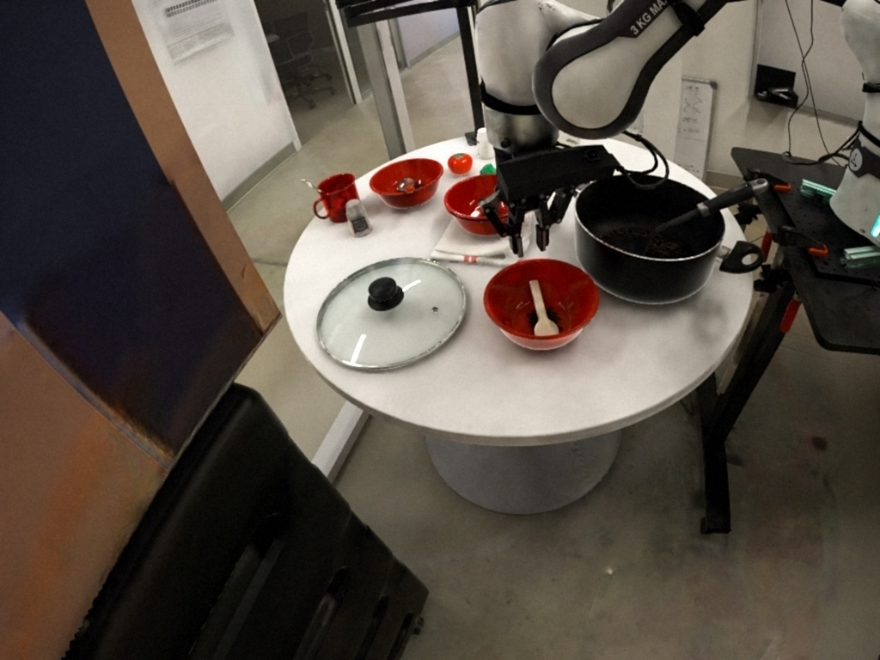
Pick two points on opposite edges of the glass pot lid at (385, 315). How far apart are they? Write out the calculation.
Physical size ~ 24.2 cm
Opposite edges: (318, 338), (463, 289)
Size in pixels = sqrt((463 - 318)**2 + (338 - 289)**2) = 153 px
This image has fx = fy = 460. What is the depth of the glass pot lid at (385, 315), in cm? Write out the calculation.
Depth = focal length * physical size / size in pixels = 460 * 24.2 / 153 = 72.8 cm
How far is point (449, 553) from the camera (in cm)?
112.8
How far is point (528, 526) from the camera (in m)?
1.14
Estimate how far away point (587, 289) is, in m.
0.63
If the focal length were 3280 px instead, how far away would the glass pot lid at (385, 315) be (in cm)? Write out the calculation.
Depth = focal length * physical size / size in pixels = 3280 * 24.2 / 153 = 518.8 cm
